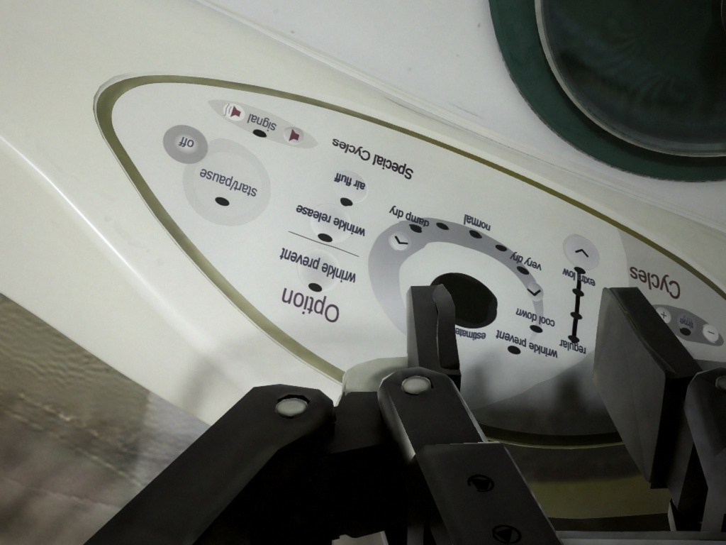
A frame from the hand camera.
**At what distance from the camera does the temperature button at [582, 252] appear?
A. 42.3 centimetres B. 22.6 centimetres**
A. 42.3 centimetres

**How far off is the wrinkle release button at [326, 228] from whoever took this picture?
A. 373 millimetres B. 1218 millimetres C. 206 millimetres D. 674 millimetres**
A. 373 millimetres

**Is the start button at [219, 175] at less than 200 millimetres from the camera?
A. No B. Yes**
A. No

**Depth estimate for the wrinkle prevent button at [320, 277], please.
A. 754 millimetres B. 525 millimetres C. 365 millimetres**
C. 365 millimetres

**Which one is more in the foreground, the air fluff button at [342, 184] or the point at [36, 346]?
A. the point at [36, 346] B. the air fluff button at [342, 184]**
B. the air fluff button at [342, 184]

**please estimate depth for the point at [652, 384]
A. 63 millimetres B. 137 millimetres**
B. 137 millimetres

